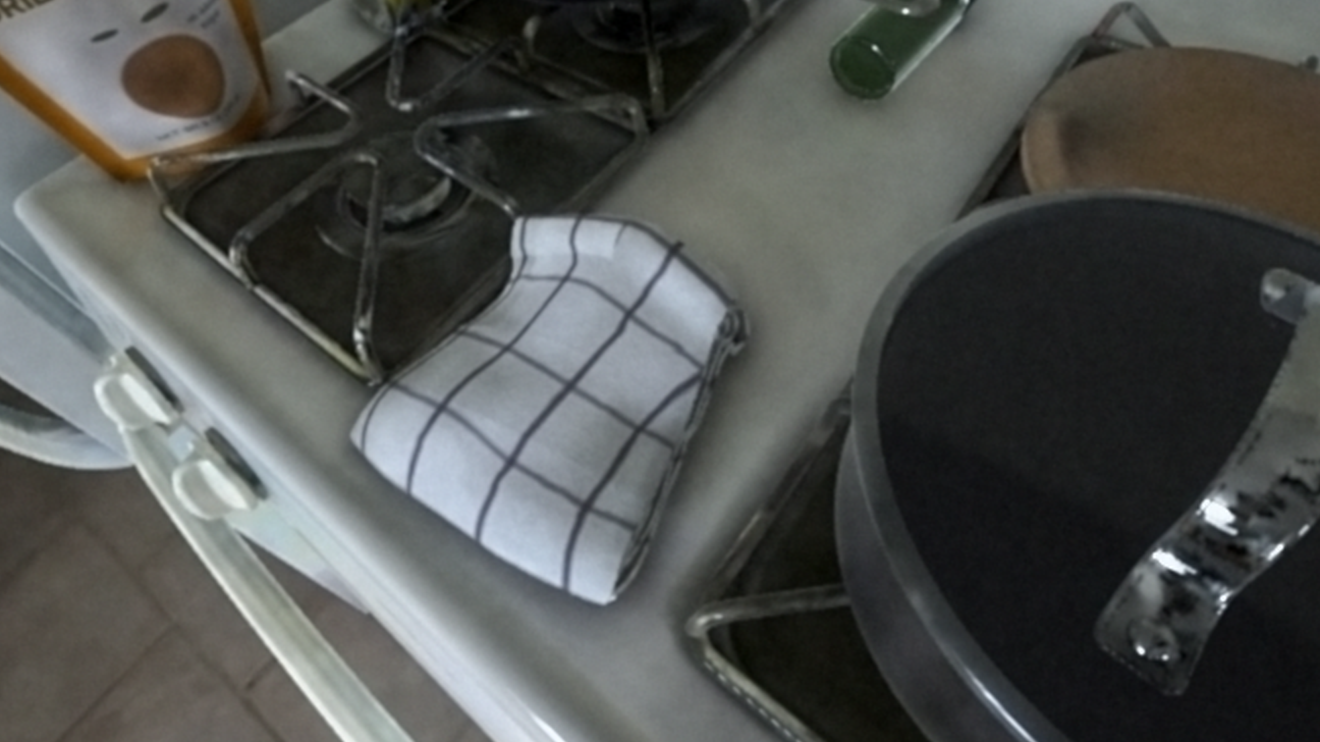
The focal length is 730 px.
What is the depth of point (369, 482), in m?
0.317
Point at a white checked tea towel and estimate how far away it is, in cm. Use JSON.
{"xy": [614, 363], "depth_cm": 30.5}
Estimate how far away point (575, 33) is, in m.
0.541
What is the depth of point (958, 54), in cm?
47.2
